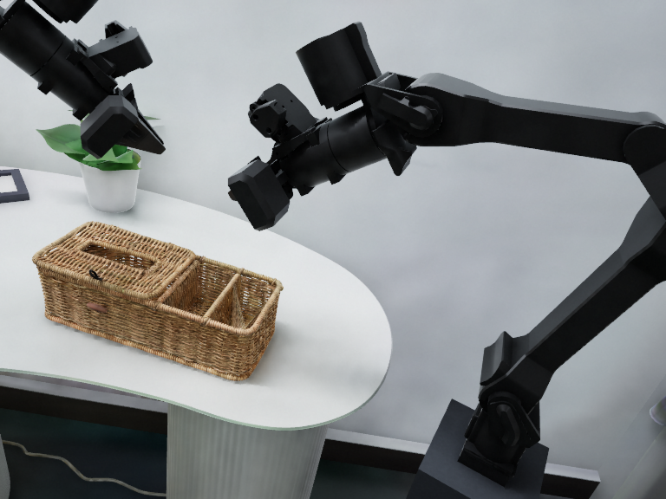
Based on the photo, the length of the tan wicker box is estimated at 33.5 centimeters.
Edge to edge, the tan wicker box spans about 15.9 centimeters.
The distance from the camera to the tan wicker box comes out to 69.3 centimeters.
